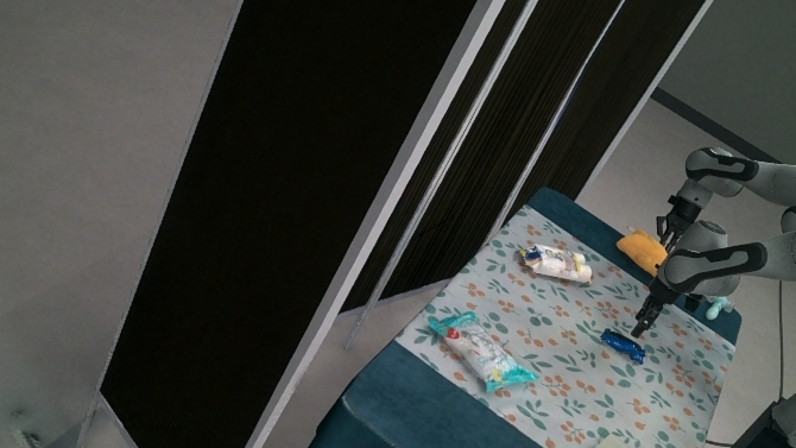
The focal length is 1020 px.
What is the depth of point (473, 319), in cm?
242.2
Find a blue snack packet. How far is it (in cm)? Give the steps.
Pixel: (629, 345)
Edge pixels: (602, 332), (643, 356)
Apparent size = √((643 - 602)² + (356 - 332)²) = 48 px
Physical size ≈ 11.8 cm
Depth = focal length · physical size / apparent size = 1020 · 11.8 / 48 = 250.8 cm
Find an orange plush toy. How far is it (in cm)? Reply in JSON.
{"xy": [648, 259], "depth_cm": 293.0}
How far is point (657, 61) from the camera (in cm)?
347.1
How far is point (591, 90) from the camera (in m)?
3.330
